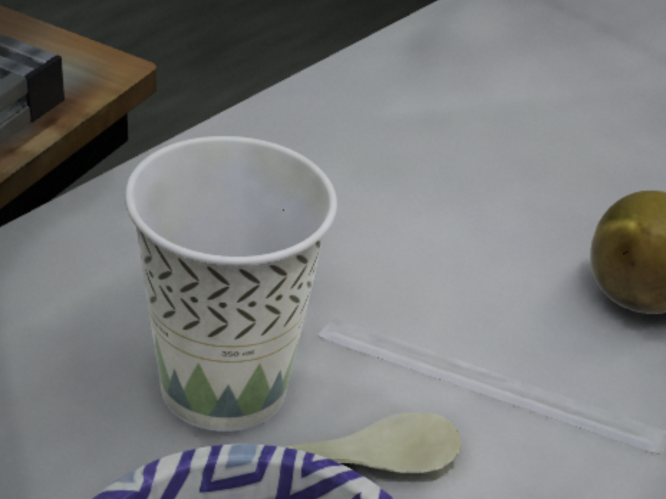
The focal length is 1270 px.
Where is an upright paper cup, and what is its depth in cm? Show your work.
Position in the image: (227, 359)
Edges: (218, 136), (272, 415)
Size in pixels = √((272 - 218)² + (415 - 136)²) = 284 px
True size ≈ 13.0 cm
Depth = focal length × true size / size in pixels = 1270 × 13.0 / 284 = 58.1 cm
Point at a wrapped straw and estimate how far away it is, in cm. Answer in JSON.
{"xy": [468, 380], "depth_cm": 62.0}
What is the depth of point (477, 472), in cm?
58.0
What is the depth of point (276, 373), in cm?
56.8
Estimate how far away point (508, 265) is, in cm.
69.7
